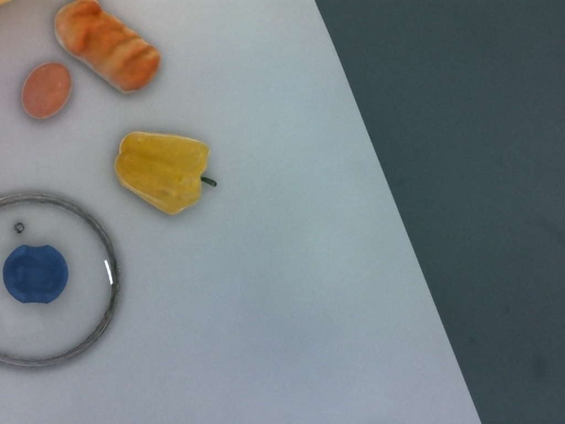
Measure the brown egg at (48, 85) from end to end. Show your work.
Physical size: about 5.9 cm
Edge pixels: (33, 116), (59, 63)
Apparent size = sqrt((59 - 33)^2 + (116 - 63)^2) = 59 px
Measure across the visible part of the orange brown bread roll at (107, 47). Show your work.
Physical size: about 11.5 cm
Edge pixels: (60, 9), (150, 81)
Apparent size = sqrt((150 - 60)^2 + (81 - 9)^2) = 115 px
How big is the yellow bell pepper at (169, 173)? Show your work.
Physical size: about 10.5 cm
Edge pixels: (115, 161), (216, 184)
Apparent size = sqrt((216 - 115)^2 + (184 - 161)^2) = 104 px
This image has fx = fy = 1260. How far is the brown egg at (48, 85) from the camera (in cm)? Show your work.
Distance = focal length * physical size / apparent size = 1260 * 5.9 / 59 = 126.0 cm
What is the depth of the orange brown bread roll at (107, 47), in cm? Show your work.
Distance = focal length * physical size / apparent size = 1260 * 11.5 / 115 = 126.0 cm
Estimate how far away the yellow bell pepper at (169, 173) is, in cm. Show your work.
Distance = focal length * physical size / apparent size = 1260 * 10.5 / 104 = 127.2 cm
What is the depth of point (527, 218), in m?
2.250
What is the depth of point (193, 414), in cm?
126.3
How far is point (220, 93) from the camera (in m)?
1.327
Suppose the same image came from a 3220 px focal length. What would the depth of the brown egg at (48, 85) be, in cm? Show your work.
Distance = focal length * physical size / apparent size = 3220 * 5.9 / 59 = 322.0 cm
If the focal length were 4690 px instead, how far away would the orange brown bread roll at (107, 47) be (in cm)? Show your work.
Distance = focal length * physical size / apparent size = 4690 * 11.5 / 115 = 469.0 cm
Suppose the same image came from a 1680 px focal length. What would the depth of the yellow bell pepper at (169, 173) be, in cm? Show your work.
Distance = focal length * physical size / apparent size = 1680 * 10.5 / 104 = 169.6 cm
